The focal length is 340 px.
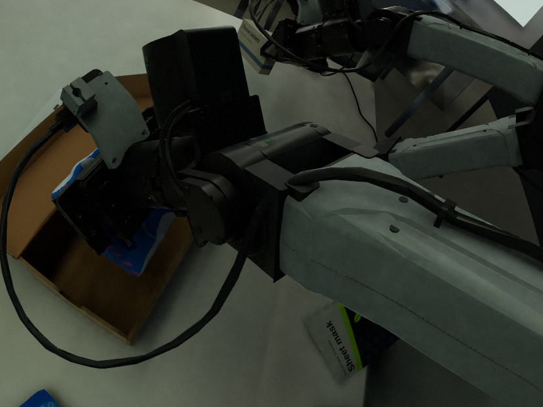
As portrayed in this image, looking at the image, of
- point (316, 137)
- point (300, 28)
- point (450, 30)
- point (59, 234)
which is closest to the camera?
point (316, 137)

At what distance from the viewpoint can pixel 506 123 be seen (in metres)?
0.356

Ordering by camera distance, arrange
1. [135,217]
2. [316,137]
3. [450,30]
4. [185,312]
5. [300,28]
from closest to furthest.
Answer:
[316,137], [135,217], [450,30], [185,312], [300,28]

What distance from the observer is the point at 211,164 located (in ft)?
0.553

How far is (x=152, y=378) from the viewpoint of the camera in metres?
0.365

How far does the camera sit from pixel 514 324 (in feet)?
0.284

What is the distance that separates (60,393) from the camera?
0.308 metres

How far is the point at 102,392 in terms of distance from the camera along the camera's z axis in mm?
331

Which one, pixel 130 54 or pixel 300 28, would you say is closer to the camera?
pixel 300 28

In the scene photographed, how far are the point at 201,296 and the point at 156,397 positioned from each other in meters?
0.151

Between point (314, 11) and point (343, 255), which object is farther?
point (314, 11)

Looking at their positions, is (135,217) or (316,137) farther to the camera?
(135,217)

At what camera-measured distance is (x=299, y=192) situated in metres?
0.133

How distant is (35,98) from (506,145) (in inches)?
28.32

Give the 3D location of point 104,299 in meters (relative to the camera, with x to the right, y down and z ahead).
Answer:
(-0.212, 0.127, 0.385)

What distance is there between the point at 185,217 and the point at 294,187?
1.232 ft

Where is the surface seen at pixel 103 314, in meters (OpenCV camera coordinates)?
(-0.210, 0.145, 0.376)

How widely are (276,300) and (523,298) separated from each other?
0.414 metres

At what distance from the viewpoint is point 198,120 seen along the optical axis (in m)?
0.185

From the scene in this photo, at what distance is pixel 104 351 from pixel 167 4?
2.505ft

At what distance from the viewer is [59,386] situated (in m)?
0.312

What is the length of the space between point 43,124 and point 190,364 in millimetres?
397

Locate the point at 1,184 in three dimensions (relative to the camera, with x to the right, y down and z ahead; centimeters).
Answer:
(-37.9, -1.3, 36.9)
